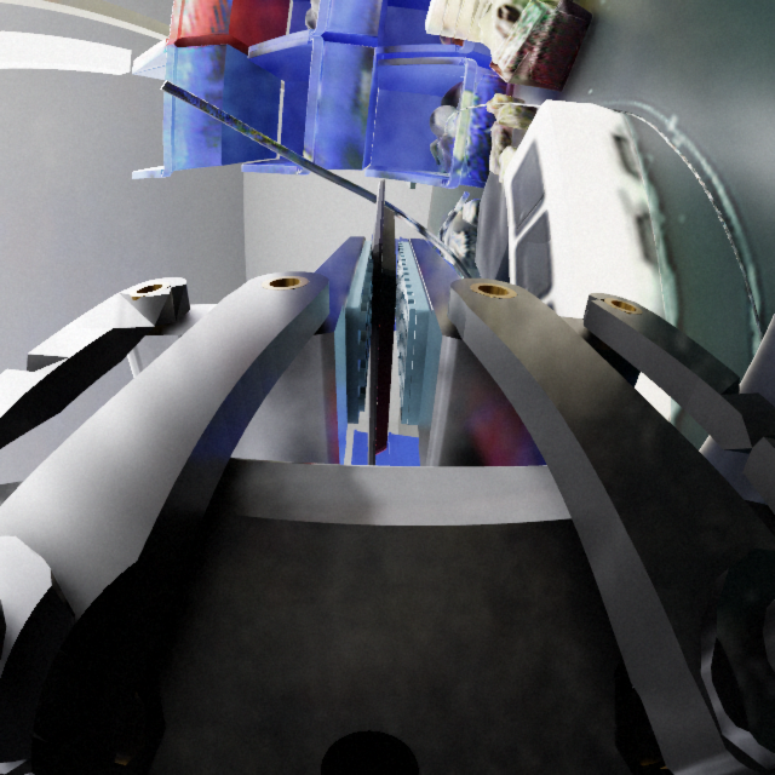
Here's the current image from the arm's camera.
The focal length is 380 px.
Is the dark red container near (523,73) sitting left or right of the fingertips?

From what I can see, right.

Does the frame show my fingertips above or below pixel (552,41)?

The fingertips appear below pixel (552,41) in the frame.

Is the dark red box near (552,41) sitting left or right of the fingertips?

From what I can see, right.

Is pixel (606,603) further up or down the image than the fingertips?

In the image, pixel (606,603) appears further down.

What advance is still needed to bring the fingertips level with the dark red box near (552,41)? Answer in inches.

The dark red box near (552,41): 5.8 in.

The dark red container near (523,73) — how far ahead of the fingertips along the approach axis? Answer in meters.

Approx. 0.168 m.

